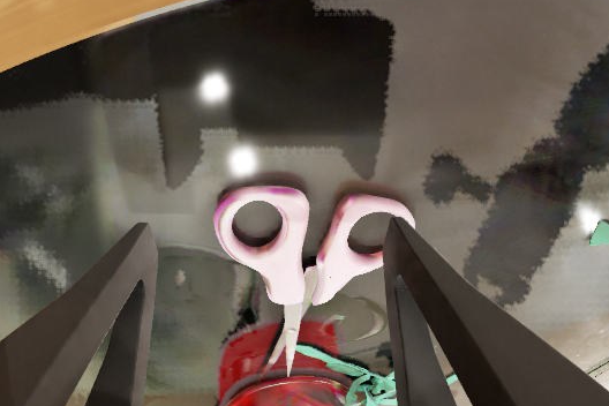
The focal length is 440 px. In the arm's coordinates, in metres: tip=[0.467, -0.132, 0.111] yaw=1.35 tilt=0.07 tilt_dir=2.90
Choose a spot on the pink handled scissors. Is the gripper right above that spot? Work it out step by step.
Pink handled scissors: at (282, 283)
Going straight down, the gripper lands at: (268, 198)
Error right in the picture ≈ 0.004 m
Error up in the picture ≈ -0.030 m
Picture right, in the arm's axes = (cos(yaw), sin(yaw)) = (cos(1.35), sin(1.35)) = (0.219, 0.976)
Picture up, in the arm's axes = (-sin(yaw), cos(yaw)) = (-0.976, 0.219)
Move = error right × picture right + error up × picture up = 0.004 × (0.219, 0.976) + (-0.030) × (-0.976, 0.219) = (0.030, -0.003) m
Goal = tip + move = (0.467, -0.132) + (0.030, -0.003) = (0.497, -0.135) m
Distance to move = √(0.030² + (-0.003)²) = 0.030 m
Lined up (within 0.02 m)? 0.030 ≥ 0.02, so no
